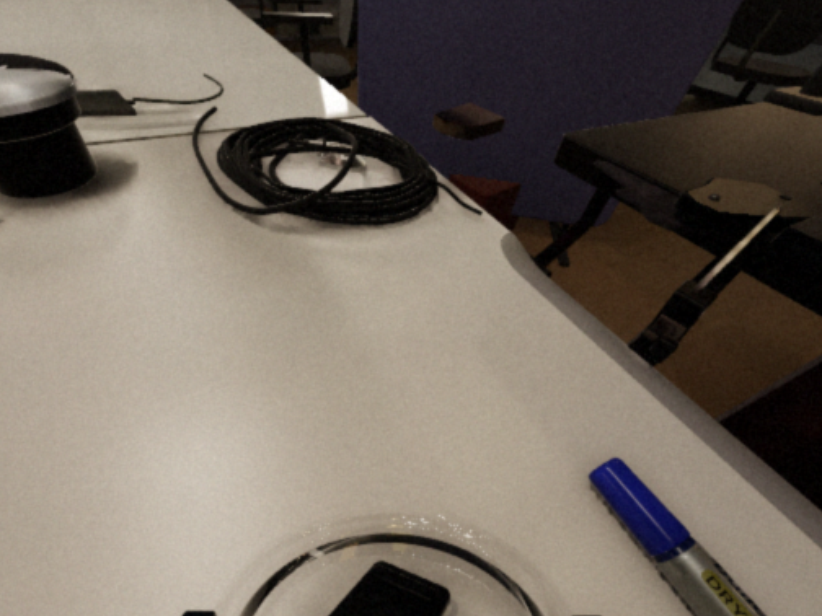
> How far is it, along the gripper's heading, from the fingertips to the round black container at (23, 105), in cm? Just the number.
24.0
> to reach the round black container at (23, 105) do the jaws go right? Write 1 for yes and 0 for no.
0
